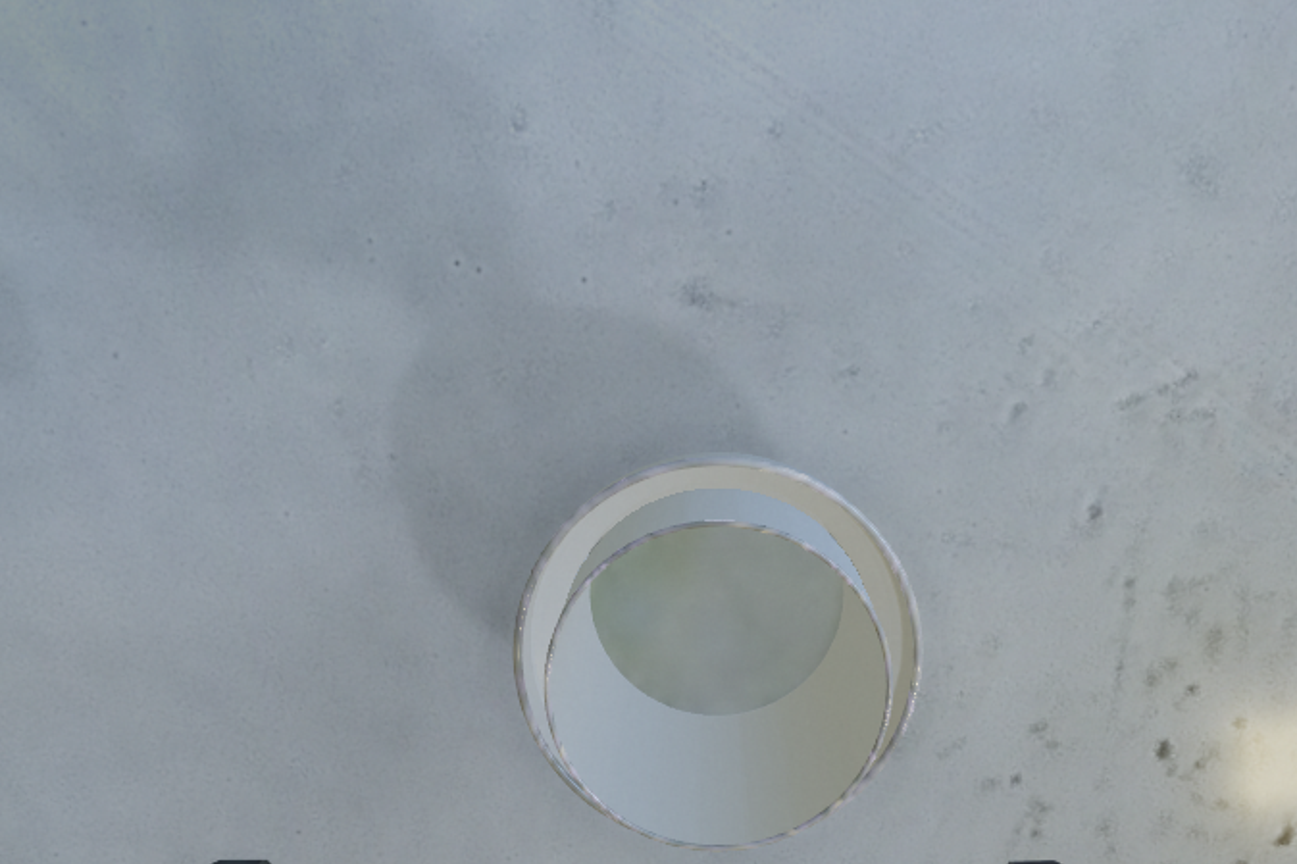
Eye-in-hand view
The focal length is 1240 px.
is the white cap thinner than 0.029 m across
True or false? false
